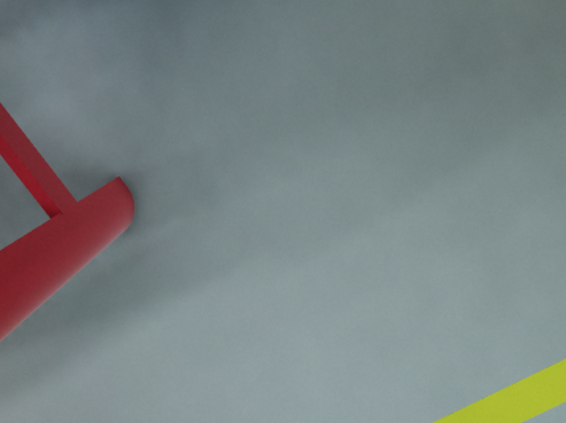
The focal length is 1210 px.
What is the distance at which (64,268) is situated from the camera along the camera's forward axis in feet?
3.205

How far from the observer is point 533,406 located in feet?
3.994

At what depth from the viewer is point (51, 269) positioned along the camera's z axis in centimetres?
94.6

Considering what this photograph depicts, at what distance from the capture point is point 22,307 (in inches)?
34.90

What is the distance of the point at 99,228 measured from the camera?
1067 mm
